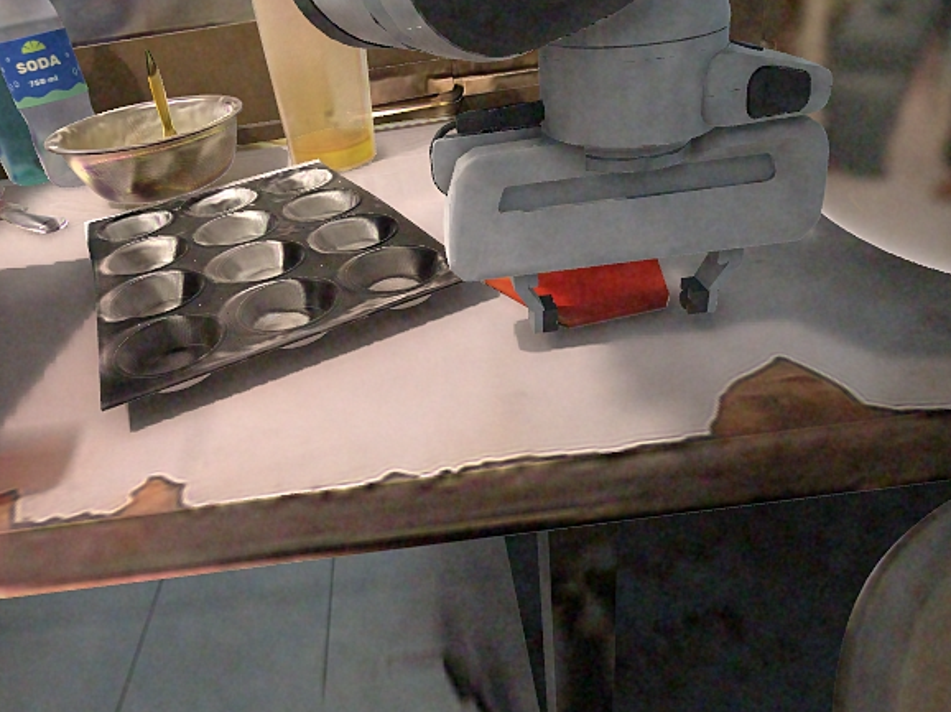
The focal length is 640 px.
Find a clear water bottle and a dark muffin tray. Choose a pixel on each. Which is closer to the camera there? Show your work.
Clear water bottle: at (45, 106), depth: about 77.7 cm
Dark muffin tray: at (308, 267), depth: about 48.9 cm
Compare the depths: 48.9 < 77.7
Answer: dark muffin tray
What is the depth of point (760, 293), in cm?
41.2
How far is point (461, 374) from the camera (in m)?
0.383
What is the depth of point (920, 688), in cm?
25.7
